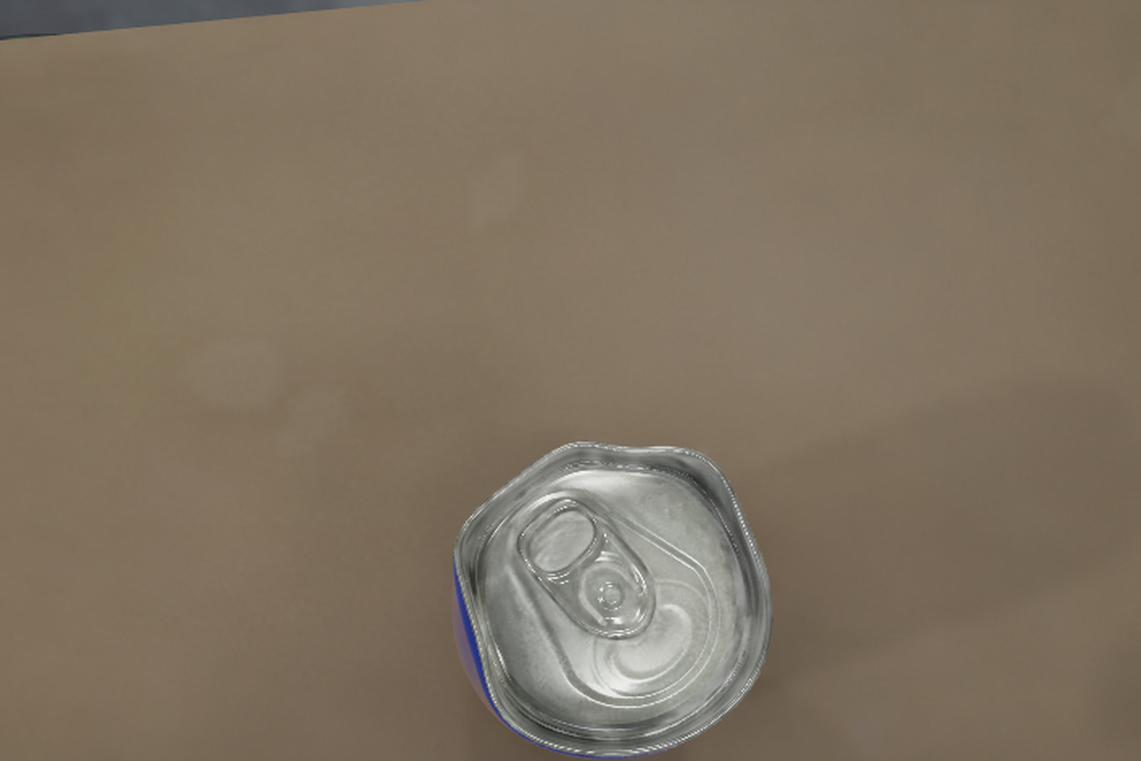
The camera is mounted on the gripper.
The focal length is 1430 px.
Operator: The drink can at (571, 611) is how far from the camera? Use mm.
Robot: Somewhere near 227 millimeters.
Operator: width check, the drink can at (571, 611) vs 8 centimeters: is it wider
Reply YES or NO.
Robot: NO
